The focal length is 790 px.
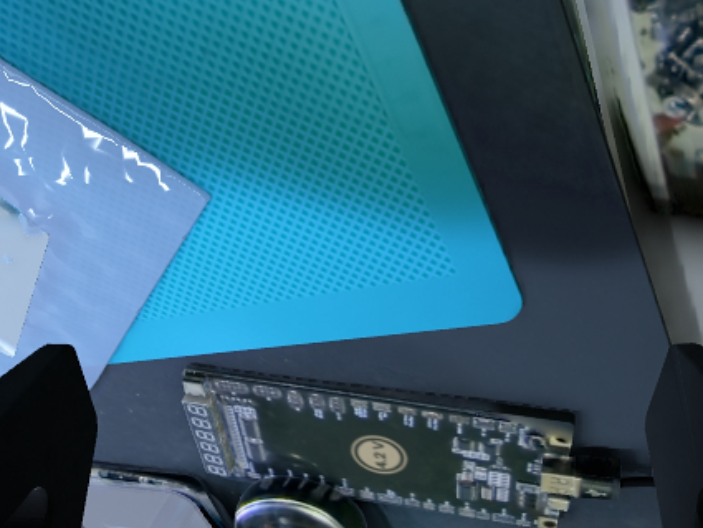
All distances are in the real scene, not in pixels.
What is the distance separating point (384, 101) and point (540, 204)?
5.0 cm

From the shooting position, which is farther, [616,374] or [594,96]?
[616,374]

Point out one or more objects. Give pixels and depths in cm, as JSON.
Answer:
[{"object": "dark circuit board", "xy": [541, 480], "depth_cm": 27.3}, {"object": "translucent plastic bag", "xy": [20, 220], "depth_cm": 24.9}]

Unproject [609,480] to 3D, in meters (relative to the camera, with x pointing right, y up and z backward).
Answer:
(0.086, -0.072, -0.263)

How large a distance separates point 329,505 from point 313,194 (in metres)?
0.15

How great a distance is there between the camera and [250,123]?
0.21 meters

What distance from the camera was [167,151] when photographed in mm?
227

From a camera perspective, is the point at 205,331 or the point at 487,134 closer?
the point at 487,134

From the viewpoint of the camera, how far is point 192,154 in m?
0.23

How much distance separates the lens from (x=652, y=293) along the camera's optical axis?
0.727 ft

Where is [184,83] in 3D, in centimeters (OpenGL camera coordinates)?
(-4.4, 4.8, -20.9)

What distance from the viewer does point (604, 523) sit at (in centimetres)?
30.2

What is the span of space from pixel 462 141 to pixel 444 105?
0.01 m

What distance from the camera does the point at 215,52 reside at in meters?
0.20

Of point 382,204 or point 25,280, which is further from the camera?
point 25,280

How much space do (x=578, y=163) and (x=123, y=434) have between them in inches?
9.28

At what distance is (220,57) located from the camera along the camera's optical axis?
0.660 feet

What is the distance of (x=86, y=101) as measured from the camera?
0.727 feet
